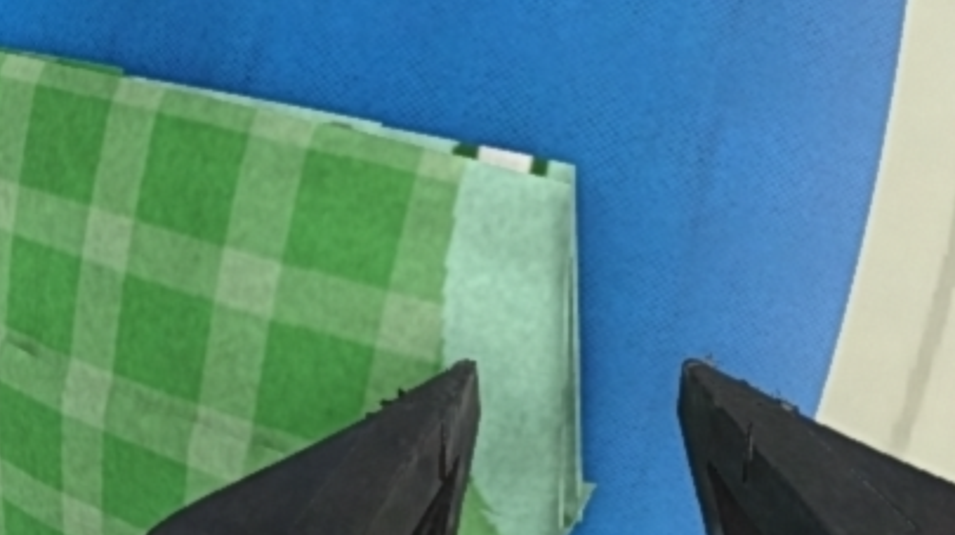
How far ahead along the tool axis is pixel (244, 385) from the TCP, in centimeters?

Around 0.8 cm to go.

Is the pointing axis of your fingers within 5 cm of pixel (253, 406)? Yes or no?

no

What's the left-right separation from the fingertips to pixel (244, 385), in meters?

0.078 m left.

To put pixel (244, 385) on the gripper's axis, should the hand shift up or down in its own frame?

You'd move down.

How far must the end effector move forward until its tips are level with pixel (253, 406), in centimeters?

Around 0.6 cm to go.

